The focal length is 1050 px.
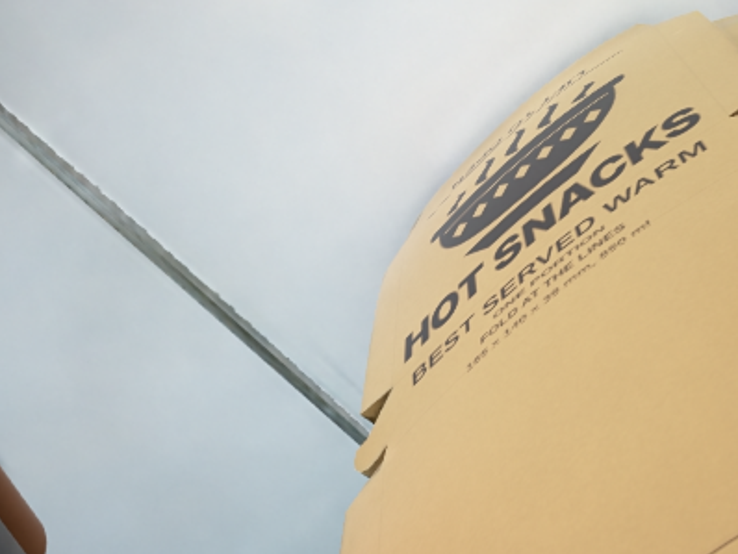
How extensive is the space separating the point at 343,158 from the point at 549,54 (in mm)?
122

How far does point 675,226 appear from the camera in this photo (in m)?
0.327

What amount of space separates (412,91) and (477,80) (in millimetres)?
34

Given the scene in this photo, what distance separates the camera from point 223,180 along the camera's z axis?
1.872 feet

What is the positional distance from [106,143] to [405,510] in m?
0.304

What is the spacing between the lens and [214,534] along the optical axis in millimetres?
679

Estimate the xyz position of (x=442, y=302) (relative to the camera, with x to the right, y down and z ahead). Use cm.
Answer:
(3.0, 1.0, 42.8)

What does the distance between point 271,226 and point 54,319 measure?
0.138 metres

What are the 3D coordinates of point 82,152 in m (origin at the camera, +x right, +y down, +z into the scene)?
(-0.151, -0.066, 0.568)

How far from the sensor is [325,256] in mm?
588

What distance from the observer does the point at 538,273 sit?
1.225 feet

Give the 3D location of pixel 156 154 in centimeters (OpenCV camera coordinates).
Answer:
(-11.2, -6.5, 56.6)

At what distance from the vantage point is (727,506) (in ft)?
0.742

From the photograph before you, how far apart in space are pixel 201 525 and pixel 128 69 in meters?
0.292

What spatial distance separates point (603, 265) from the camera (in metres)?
0.341

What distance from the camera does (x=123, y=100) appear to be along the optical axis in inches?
21.79

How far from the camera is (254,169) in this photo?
56.7 centimetres
